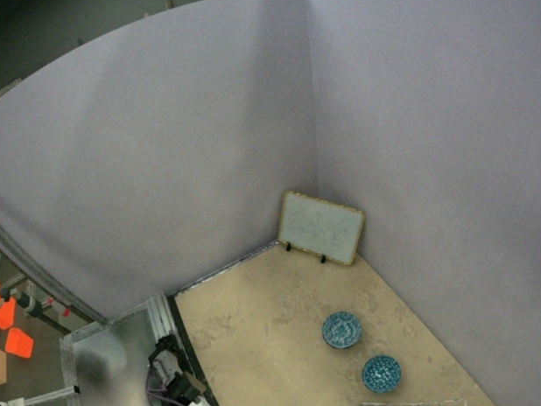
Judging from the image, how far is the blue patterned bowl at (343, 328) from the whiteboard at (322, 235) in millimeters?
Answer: 344
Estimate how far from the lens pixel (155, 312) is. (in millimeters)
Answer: 919
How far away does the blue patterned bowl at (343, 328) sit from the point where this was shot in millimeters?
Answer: 769
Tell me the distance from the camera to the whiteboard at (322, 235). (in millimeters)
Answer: 967
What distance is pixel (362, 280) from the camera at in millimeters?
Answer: 904
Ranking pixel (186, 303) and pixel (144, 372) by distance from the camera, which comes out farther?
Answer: pixel (186, 303)
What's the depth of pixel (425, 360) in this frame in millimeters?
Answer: 652
